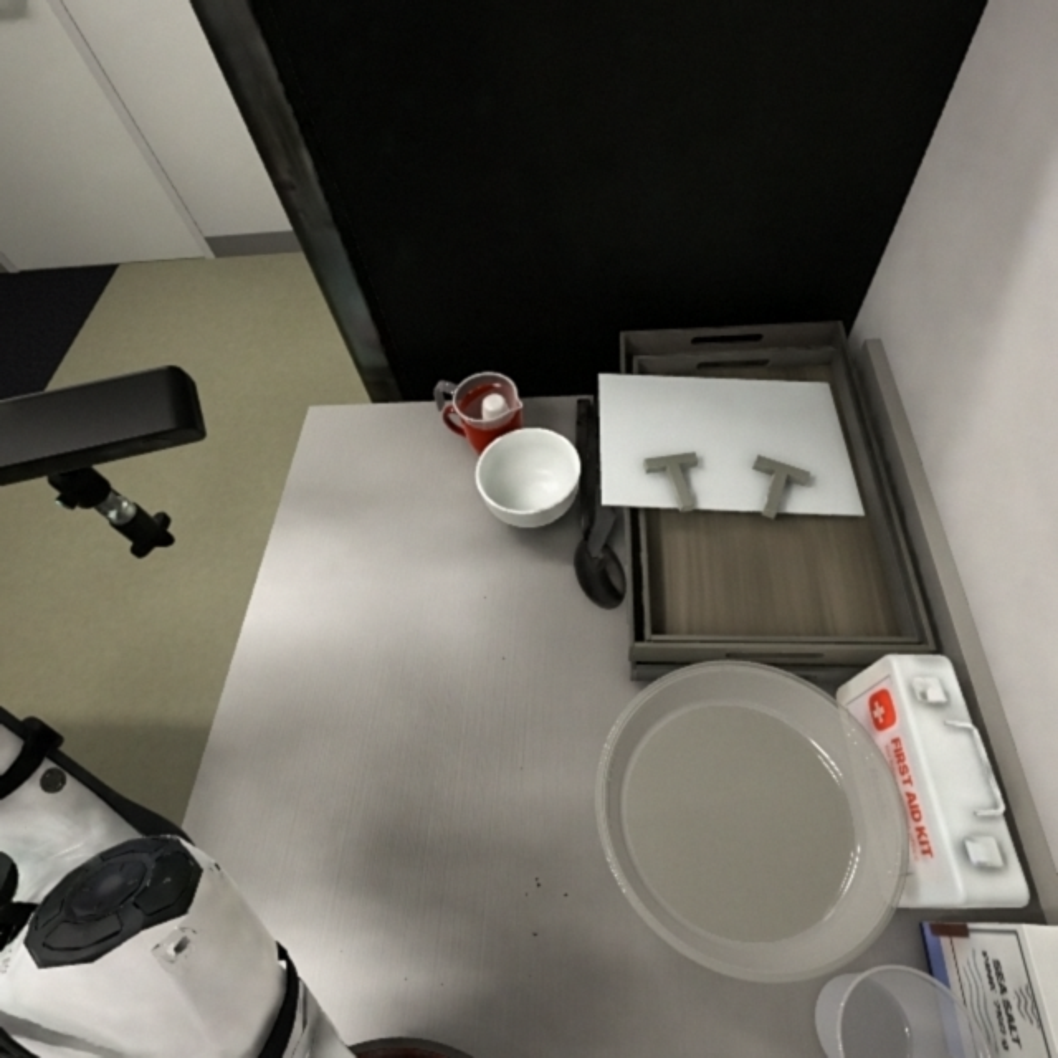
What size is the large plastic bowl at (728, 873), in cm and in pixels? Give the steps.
True size ≈ 26.1 cm
Opposite edges: (648, 925), (856, 718)
Size in pixels = √((856 - 648)² + (925 - 718)²) = 293 px
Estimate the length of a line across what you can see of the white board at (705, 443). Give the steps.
True size ≈ 29.8 cm
Opposite edges: (600, 439), (846, 449)
Size in pixels = √((846 - 600)² + (449 - 439)²) = 246 px
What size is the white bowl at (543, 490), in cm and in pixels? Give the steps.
True size ≈ 13.0 cm
Opposite edges: (476, 477), (578, 477)
Size in pixels = 578 - 476 = 102 px
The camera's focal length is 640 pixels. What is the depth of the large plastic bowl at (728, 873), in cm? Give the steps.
Distance = focal length × true size / size in pixels = 640 × 26.1 / 293 = 57.0 cm
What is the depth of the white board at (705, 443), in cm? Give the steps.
Distance = focal length × true size / size in pixels = 640 × 29.8 / 246 = 77.5 cm
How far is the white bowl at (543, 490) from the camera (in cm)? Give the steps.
Distance = focal length × true size / size in pixels = 640 × 13.0 / 102 = 81.6 cm
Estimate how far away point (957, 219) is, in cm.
62.2
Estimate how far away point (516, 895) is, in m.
0.614
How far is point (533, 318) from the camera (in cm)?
90.2
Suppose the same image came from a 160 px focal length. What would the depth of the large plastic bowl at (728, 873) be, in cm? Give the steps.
Distance = focal length × true size / size in pixels = 160 × 26.1 / 293 = 14.3 cm
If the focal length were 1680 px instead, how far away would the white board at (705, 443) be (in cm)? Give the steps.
Distance = focal length × true size / size in pixels = 1680 × 29.8 / 246 = 203.5 cm
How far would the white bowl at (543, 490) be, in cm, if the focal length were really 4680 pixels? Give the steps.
Distance = focal length × true size / size in pixels = 4680 × 13.0 / 102 = 596.5 cm
